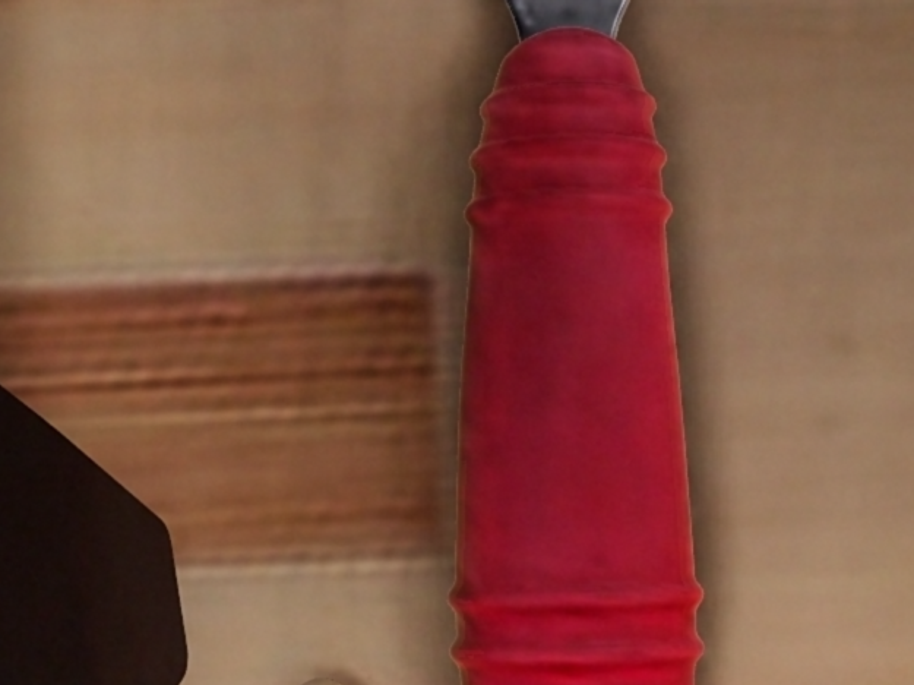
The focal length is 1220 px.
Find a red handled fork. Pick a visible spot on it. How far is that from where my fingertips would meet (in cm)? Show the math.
Where the fingertips would meet: pixel (574, 590), depth ≈ 8.7 cm
Red handled fork: pixel (563, 650), depth ≈ 11.0 cm
Ahead = object depth - fingertip depth = 11.0 - 8.7 = 2.3 cm
Right of the fingertips ≈ -0.2 cm
Down from the fingertips ≈ 0.8 cm
Total distance = √(ahead² + right² + down²) = √(2.3² + (-0.2)² + 0.8²) = 2.4 cm
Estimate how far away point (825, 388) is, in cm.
12.7
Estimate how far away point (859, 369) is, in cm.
12.7
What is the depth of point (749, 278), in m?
0.13
